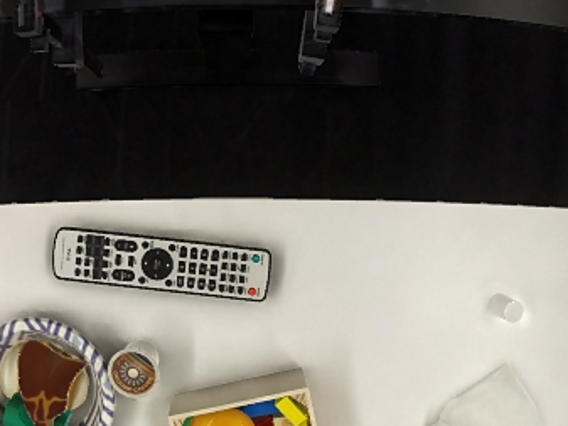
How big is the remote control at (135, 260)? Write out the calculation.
Real size ≈ 20.6 cm
Edge pixels: (52, 251), (269, 276)
Size in pixels = √((269 - 52)² + (276 - 251)²) = 218 px
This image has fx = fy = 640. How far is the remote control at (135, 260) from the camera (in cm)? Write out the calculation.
Distance = focal length × real size / size in pixels = 640 × 20.6 / 218 = 60.5 cm
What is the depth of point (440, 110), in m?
1.345
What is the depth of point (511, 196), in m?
1.397
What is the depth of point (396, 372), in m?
0.644
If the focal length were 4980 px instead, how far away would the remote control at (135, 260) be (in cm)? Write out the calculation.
Distance = focal length × real size / size in pixels = 4980 × 20.6 / 218 = 470.6 cm
